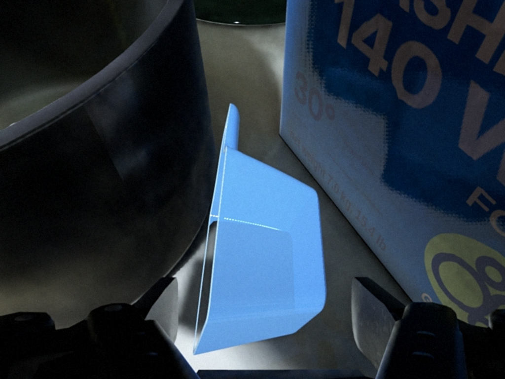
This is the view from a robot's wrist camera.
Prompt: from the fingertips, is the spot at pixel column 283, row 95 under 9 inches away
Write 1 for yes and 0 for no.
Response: 1

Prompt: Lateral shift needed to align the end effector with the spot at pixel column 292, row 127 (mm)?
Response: right: 19 millimeters

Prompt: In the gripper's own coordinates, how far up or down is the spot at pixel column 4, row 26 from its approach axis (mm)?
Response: up: 143 millimeters

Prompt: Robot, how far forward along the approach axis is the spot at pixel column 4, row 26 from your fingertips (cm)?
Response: 8.0 centimeters

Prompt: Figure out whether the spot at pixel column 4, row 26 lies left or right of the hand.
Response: left

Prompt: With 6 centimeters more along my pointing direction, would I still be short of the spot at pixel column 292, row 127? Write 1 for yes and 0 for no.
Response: 1

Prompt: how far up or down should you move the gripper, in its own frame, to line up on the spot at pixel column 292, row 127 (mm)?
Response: up: 81 millimeters

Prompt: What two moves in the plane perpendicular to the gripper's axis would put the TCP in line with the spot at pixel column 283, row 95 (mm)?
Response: right: 13 millimeters, up: 98 millimeters

